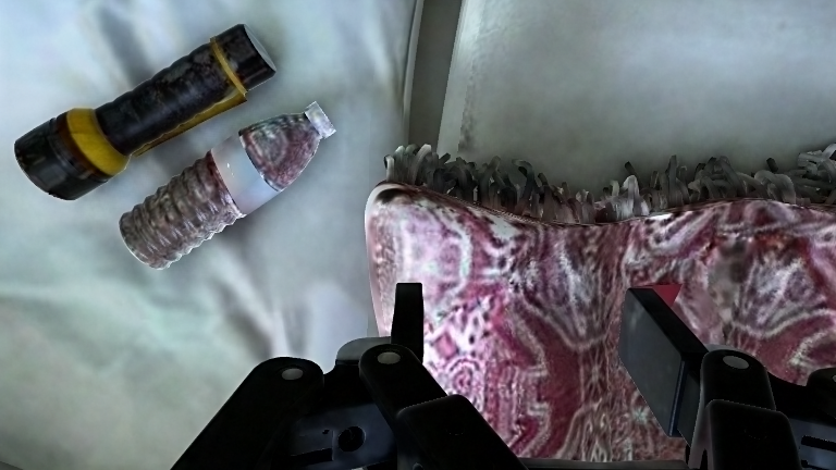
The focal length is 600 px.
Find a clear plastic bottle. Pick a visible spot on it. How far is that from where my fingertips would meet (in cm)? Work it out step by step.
Where the fingertips would meet: at (519, 314), depth ≈ 17.1 cm
Clear plastic bottle: at (156, 237), depth ≈ 48.4 cm
Ahead = object depth - fingertip depth = 48.4 - 17.1 = 31.3 cm
Right of the fingertips ≈ -24.0 cm
Down from the fingertips ≈ -2.1 cm
Distance = √(ahead² + right² + down²) = √(31.3² + (-24.0)² + (-2.1)²) = 39.5 cm
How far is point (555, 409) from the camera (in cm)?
38.1
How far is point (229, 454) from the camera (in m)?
0.09
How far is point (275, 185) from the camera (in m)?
0.49
